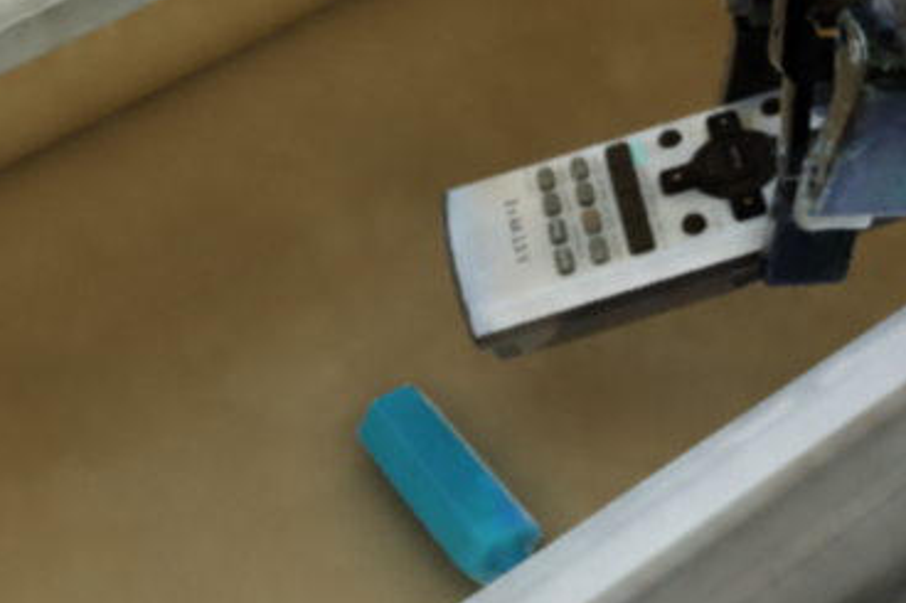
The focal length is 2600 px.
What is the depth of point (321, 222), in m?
0.751
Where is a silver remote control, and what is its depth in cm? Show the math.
Location: (616, 215)
Edge pixels: (603, 142), (656, 314)
Size in the image = sqrt((656 - 603)**2 + (314 - 142)**2) = 180 px
True size ~ 4.8 cm
Depth = focal length * true size / size in the image = 2600 * 4.8 / 180 = 69.3 cm
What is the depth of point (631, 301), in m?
0.640
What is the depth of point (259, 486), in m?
0.679
